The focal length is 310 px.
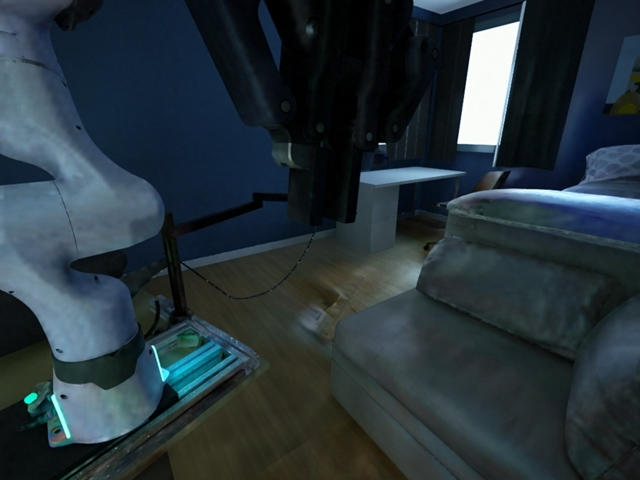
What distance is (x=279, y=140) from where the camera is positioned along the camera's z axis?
13.8 cm

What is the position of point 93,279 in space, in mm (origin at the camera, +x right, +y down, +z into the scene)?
(-334, 58, 450)

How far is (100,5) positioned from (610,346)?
1.349 m

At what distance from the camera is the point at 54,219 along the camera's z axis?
371 millimetres

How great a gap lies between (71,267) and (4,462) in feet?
1.473

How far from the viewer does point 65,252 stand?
0.390 meters

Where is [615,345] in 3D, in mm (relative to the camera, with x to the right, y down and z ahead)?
(816, 293, 844)

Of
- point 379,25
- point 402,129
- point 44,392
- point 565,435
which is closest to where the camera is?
point 379,25

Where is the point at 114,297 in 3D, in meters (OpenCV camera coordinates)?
(-0.301, 0.085, 0.448)

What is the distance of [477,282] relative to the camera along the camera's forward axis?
132.5 centimetres

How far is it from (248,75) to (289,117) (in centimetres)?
2.1

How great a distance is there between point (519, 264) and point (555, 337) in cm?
29.6

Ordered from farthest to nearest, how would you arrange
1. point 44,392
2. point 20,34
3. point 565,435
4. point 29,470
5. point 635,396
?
point 565,435 > point 635,396 > point 44,392 > point 29,470 > point 20,34

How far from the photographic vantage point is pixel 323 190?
146 millimetres

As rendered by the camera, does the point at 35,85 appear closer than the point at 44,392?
Yes

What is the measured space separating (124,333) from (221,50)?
489mm

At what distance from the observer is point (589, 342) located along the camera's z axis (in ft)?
3.111

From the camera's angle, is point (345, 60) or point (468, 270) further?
point (468, 270)

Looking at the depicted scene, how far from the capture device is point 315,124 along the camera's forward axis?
0.131 meters

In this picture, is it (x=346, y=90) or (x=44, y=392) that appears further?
(x=44, y=392)

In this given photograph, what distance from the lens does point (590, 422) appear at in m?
0.728

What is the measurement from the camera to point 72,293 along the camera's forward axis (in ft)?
1.317

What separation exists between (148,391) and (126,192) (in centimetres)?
33.4
